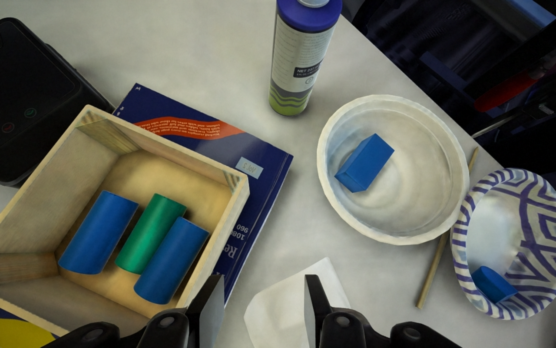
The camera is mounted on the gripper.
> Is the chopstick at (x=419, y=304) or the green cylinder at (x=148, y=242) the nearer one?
the green cylinder
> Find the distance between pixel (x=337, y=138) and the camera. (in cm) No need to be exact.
28 cm
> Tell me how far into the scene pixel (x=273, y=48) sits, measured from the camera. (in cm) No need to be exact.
22 cm
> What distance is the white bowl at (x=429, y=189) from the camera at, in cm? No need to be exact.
27 cm
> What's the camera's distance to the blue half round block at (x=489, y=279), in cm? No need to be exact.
24 cm
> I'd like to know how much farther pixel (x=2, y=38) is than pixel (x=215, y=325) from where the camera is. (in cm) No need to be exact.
12 cm
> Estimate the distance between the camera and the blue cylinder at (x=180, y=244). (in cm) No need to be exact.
18 cm
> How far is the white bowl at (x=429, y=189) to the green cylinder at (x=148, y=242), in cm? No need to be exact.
28 cm
